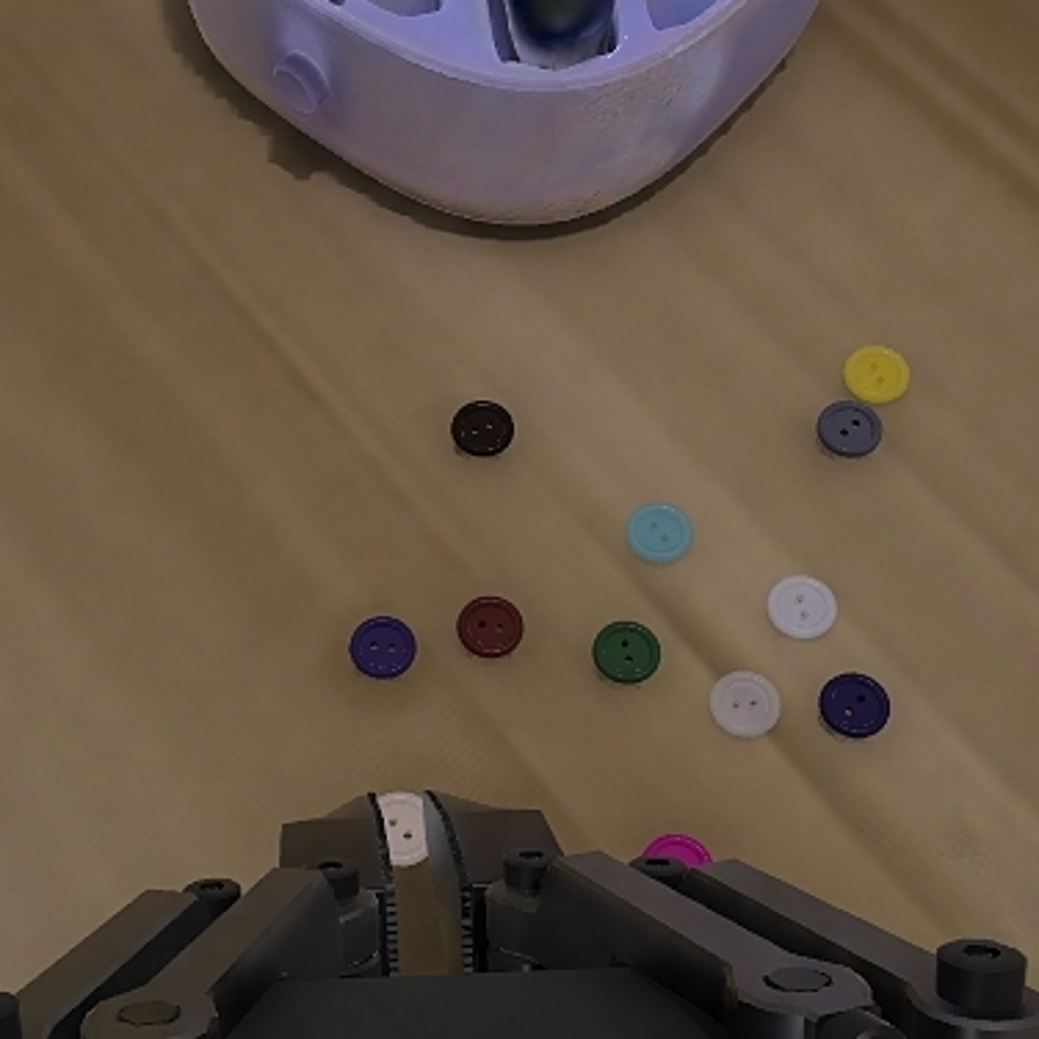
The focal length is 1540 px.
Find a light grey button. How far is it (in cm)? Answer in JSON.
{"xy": [722, 692], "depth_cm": 25.5}
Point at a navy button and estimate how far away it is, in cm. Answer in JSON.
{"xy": [866, 711], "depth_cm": 25.2}
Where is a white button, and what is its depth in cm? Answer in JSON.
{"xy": [819, 603], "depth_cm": 26.0}
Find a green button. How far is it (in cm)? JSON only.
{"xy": [606, 653], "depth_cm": 25.9}
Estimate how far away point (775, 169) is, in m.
0.300
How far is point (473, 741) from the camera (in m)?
0.256
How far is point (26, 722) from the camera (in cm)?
26.2
